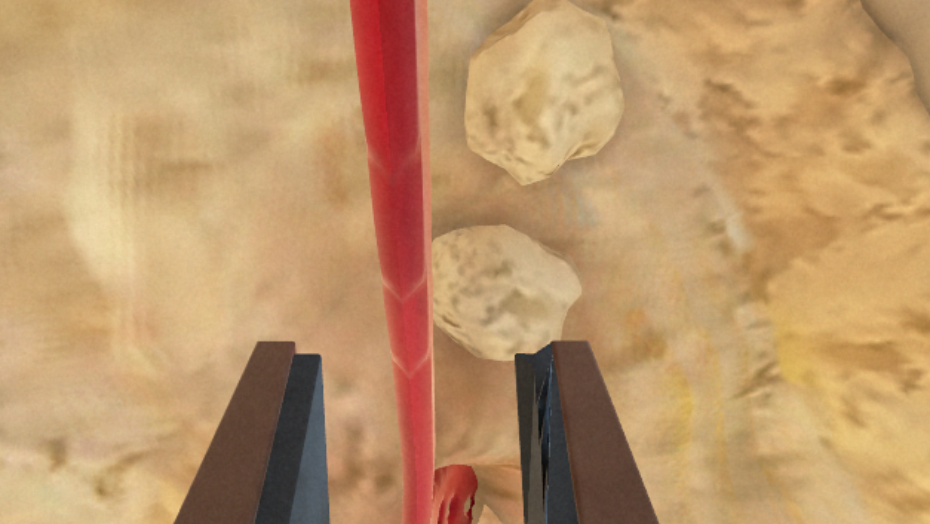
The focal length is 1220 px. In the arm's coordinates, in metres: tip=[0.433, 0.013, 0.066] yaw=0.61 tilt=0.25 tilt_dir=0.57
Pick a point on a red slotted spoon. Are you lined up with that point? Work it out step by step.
Red slotted spoon: at (407, 253)
Where the gripper would land: (288, 122)
Offset right in the picture ≈ 0.001 m
Offset up in the picture ≈ 0.017 m (measured parallel to the ground, though from here the point appears below the landing spot)
Picture right, in the arm's axes = (cos(yaw), sin(yaw)) = (cos(0.61), sin(0.61)) = (0.820, 0.573)
Picture up, in the arm's axes = (-sin(yaw), cos(yaw)) = (-0.573, 0.820)
Move = offset right × picture right + offset up × picture up = 0.001 × (0.820, 0.573) + 0.017 × (-0.573, 0.820) = (-0.009, 0.015) m
New position = tip + move = (0.433, 0.013) + (-0.009, 0.015) = (0.424, 0.028) m
Length of the move = √((-0.009)² + 0.015²) = 0.017 m
Lined up (within 0.02 m)? 0.017 < 0.02, so yes
